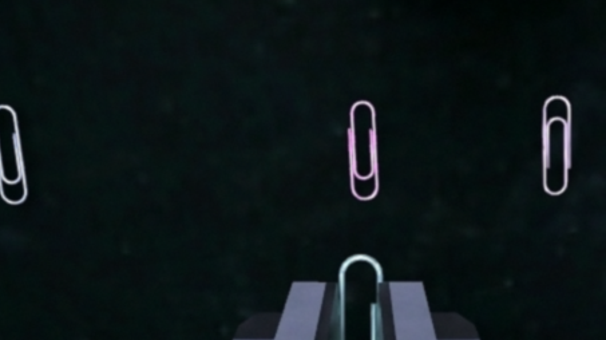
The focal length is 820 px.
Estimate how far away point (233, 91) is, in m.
0.224
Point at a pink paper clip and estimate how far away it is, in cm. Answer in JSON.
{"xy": [353, 153], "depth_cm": 22.7}
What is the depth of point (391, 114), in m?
0.226
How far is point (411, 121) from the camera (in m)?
0.226
